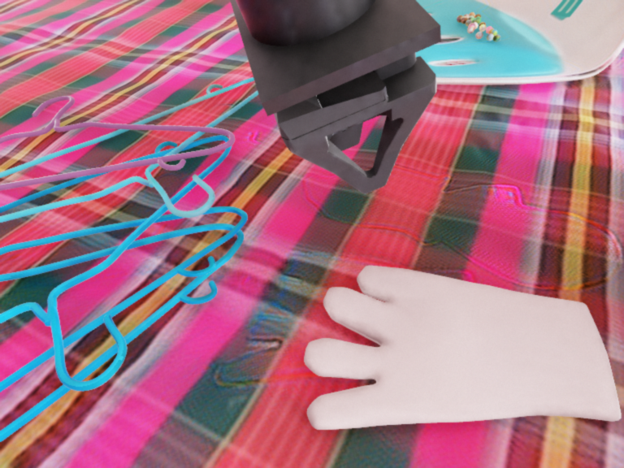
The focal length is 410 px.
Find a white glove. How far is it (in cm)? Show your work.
Pixel: (452, 363)
Endpoints: (305, 349), (601, 339)
Size in pixels = √((601 - 305)² + (349 - 339)²) = 296 px
Real size ≈ 18.4 cm
Depth = focal length × real size / size in pixels = 410 × 18.4 / 296 = 25.5 cm
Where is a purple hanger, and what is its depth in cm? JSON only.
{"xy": [25, 183], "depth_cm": 39.0}
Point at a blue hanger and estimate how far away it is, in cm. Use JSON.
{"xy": [59, 356], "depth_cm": 24.5}
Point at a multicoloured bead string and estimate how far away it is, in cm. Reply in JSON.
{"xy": [471, 22], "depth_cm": 61.5}
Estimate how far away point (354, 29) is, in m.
0.15
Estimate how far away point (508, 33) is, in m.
0.60
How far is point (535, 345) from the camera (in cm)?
24.9
